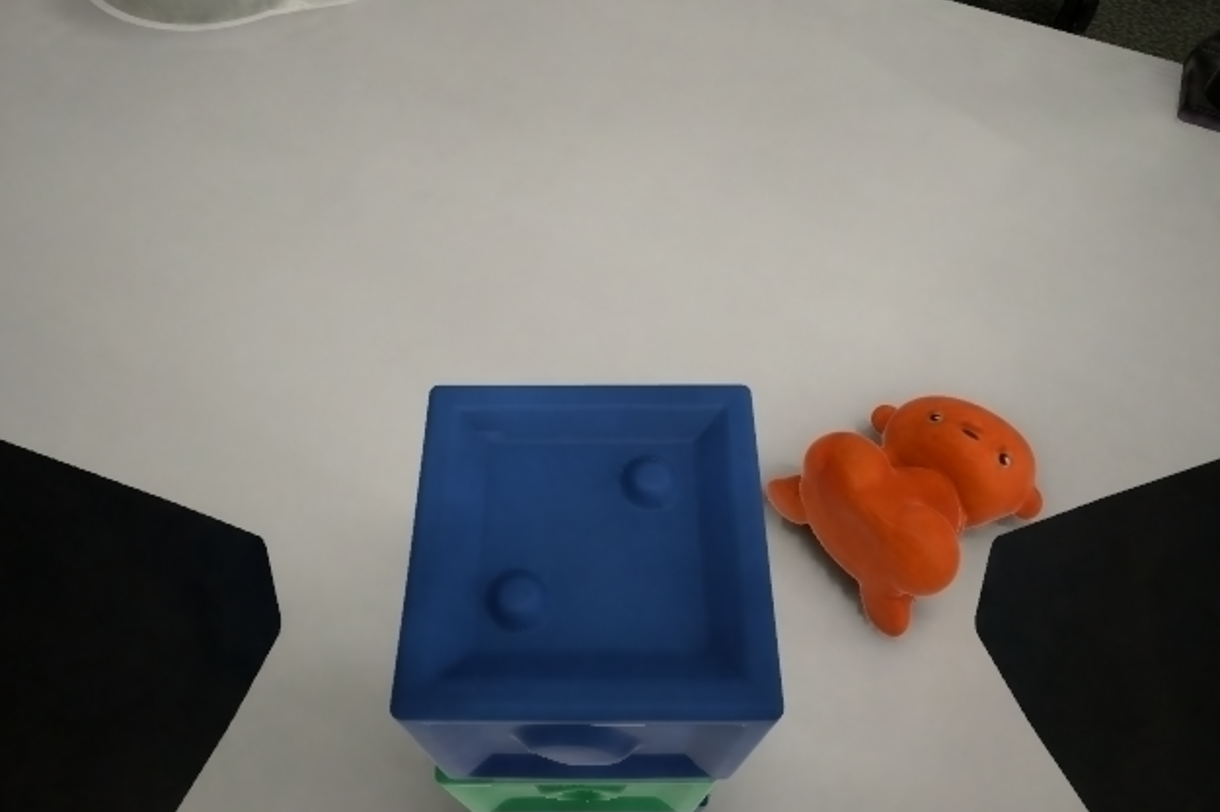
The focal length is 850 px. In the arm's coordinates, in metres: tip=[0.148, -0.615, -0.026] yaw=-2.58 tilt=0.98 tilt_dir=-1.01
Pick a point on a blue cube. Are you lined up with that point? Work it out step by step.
Blue cube: at (554, 659)
Going straight down, the gripper lands at: (623, 666)
Error right in the image ≈ -0.010 m
Error up in the image ≈ 0.001 m
Image right, in the arm's axes = (cos(yaw), sin(yaw)) = (cos(-2.58), sin(-2.58)) = (-0.846, -0.533)
Image up, in the arm's axes = (-sin(yaw), cos(yaw)) = (0.533, -0.846)
Move = error right × image right + error up × image up = -0.010 × (-0.846, -0.533) + 0.001 × (0.533, -0.846) = (0.009, 0.004) m
Target = tip + move = (0.148, -0.615) + (0.009, 0.004) = (0.157, -0.611) m
Length of the move = √(0.009² + 0.004²) = 0.010 m
Lined up (within 0.02 m)? 0.010 < 0.02, so yes
